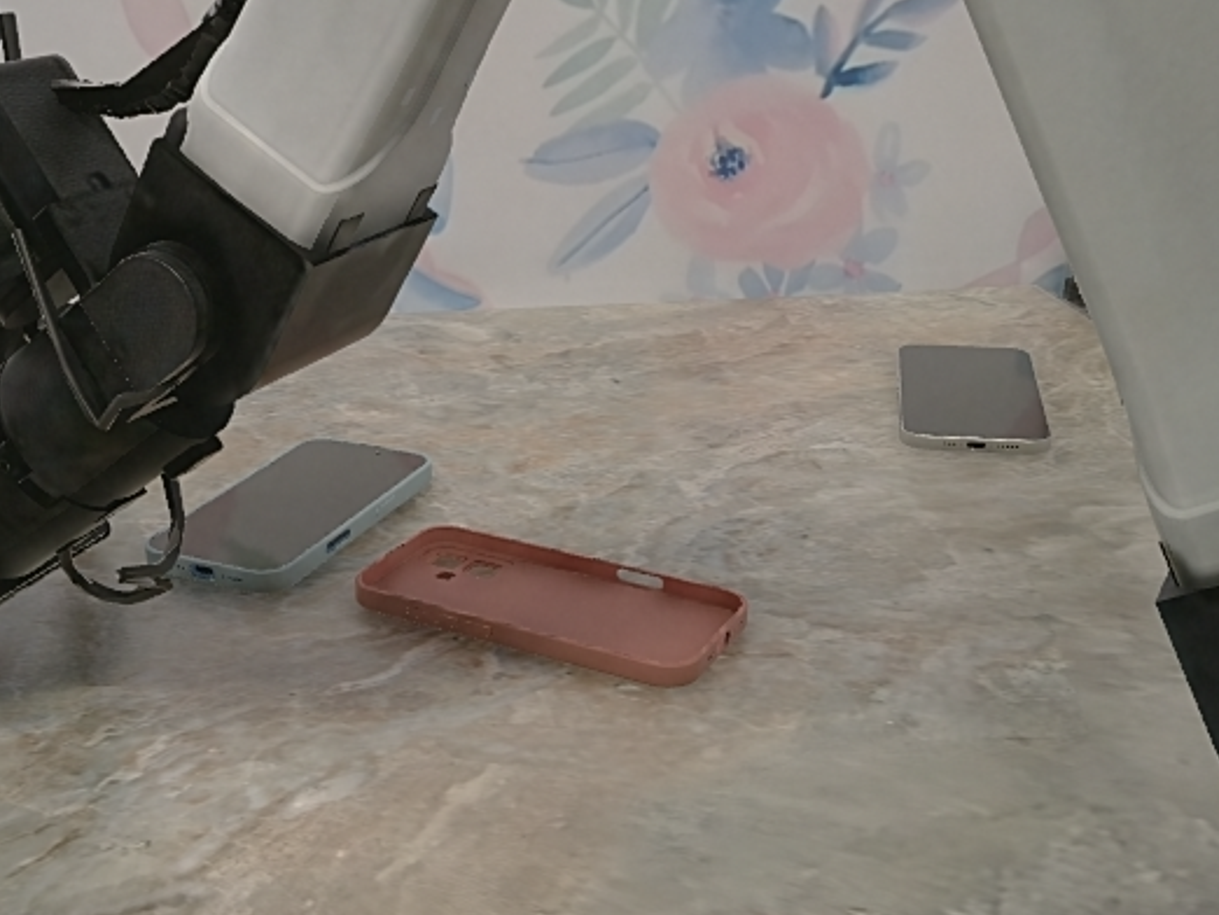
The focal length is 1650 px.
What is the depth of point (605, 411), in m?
0.892
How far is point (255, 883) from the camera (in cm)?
50.6
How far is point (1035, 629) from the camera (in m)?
0.648
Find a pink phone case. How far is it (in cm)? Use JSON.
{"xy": [559, 603], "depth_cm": 67.1}
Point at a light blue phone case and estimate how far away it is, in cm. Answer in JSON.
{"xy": [274, 577], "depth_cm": 68.9}
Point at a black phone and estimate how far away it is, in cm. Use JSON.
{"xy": [967, 381], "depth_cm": 89.1}
